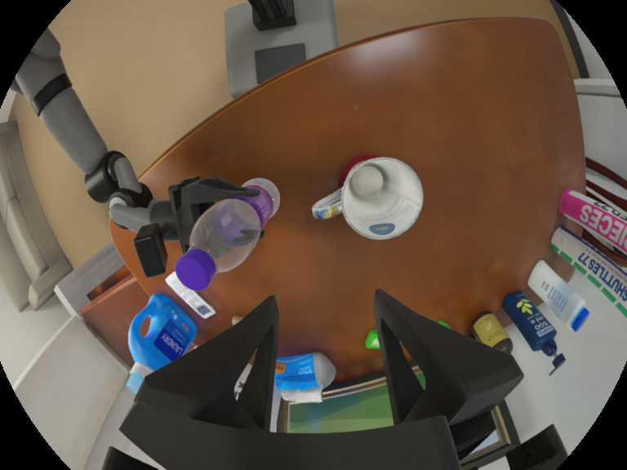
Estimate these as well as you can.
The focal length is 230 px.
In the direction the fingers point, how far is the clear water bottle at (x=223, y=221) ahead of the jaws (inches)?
3.4 in
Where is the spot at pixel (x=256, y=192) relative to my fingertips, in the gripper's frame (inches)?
2.9 in to the left, 0.5 in up, 6.6 in forward
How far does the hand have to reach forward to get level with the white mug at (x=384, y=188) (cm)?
24.4 cm
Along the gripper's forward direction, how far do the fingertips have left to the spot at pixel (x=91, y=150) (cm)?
12.9 cm
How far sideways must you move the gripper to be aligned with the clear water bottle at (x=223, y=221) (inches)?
3.3 in to the left
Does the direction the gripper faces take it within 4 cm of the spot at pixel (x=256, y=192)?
no
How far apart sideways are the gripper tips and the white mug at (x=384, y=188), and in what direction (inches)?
3.9 in to the right
